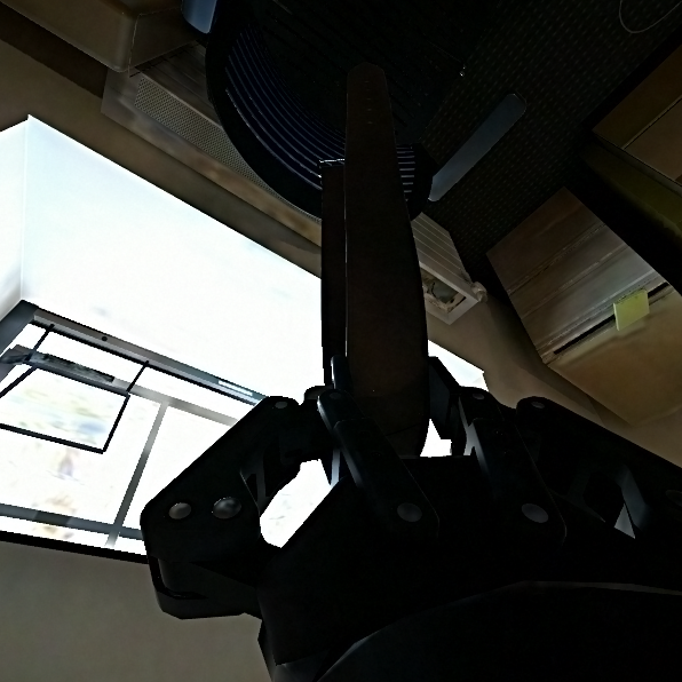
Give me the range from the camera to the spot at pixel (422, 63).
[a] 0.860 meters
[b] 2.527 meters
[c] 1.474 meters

a

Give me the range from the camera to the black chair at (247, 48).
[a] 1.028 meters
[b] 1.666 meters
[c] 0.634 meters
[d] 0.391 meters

c

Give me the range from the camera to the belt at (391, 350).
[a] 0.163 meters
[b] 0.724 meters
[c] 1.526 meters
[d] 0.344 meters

a

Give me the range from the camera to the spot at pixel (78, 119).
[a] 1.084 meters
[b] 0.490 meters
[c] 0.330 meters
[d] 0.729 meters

d

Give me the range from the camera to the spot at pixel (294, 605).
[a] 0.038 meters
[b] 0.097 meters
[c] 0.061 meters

c

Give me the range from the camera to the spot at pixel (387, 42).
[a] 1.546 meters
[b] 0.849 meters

b

